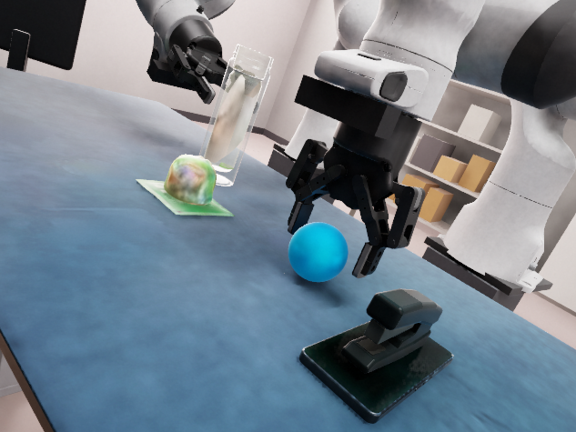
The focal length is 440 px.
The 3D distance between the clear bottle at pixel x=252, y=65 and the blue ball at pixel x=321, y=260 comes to 31.9 centimetres.
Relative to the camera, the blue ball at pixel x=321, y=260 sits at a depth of 43.4 centimetres.
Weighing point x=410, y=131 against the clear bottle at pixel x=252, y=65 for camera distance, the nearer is point x=410, y=131.
